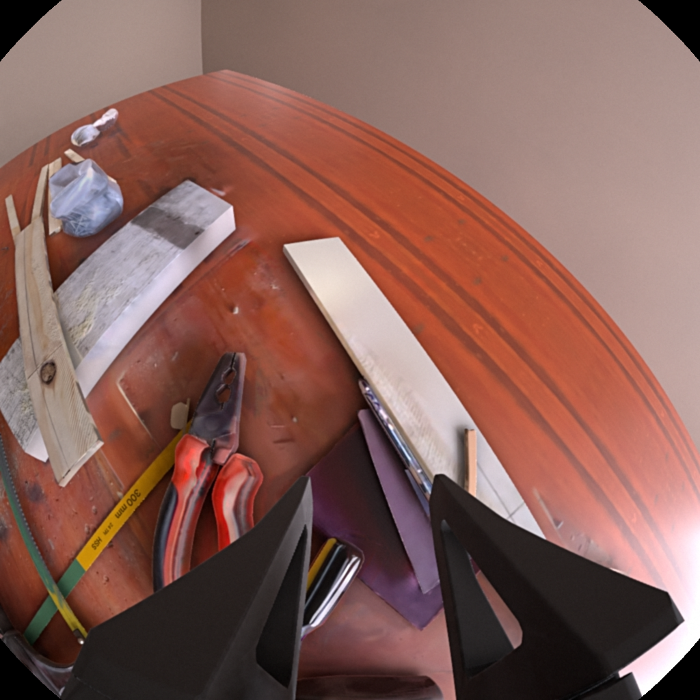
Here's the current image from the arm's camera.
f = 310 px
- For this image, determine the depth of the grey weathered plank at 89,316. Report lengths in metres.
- 0.190 m
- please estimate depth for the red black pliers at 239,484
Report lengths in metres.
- 0.169 m
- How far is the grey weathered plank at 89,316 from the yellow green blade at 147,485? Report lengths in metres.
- 0.141 m
